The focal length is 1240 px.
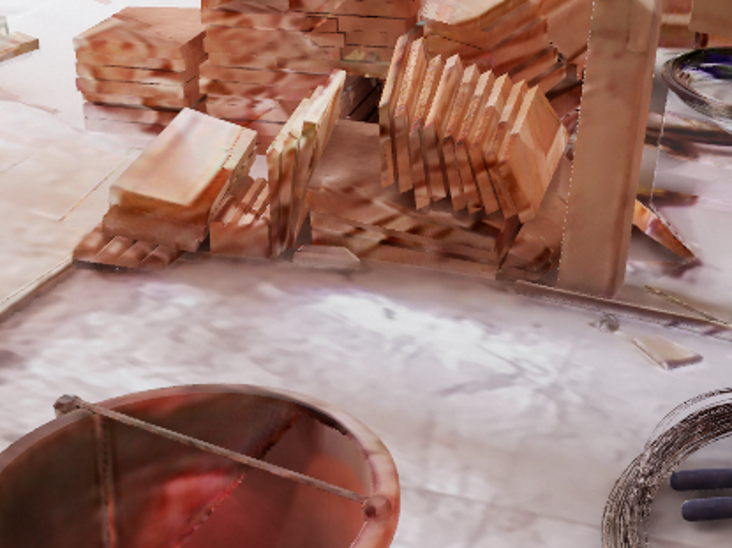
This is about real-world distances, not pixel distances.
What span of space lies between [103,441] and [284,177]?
554 mm

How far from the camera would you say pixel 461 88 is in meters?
1.336

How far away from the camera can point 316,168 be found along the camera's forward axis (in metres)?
1.356

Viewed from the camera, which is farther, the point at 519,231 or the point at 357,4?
the point at 357,4

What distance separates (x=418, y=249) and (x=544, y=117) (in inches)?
8.45

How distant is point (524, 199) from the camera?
124.7cm

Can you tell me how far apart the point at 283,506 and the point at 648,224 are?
60.5 cm

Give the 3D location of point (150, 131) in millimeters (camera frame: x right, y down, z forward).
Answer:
(-279, -187, 1654)

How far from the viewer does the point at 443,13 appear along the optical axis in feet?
4.858

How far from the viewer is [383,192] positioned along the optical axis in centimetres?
130.5

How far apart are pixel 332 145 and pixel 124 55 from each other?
0.372 m

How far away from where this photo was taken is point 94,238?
1.325 meters

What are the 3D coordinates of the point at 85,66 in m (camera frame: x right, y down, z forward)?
(-0.363, -0.271, 1.657)

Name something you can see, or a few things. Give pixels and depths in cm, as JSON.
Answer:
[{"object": "orange bucket", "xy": [219, 511], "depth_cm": 81.1}, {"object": "upright tiles", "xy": [307, 134], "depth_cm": 126.6}, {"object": "leaning tiles", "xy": [498, 154], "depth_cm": 123.6}, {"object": "black coil", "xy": [708, 73], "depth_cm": 178.6}]

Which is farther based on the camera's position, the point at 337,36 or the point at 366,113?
the point at 366,113

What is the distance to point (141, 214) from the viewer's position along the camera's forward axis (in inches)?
51.78

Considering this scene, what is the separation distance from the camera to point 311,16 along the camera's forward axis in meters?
1.496

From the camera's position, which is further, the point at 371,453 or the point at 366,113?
the point at 366,113
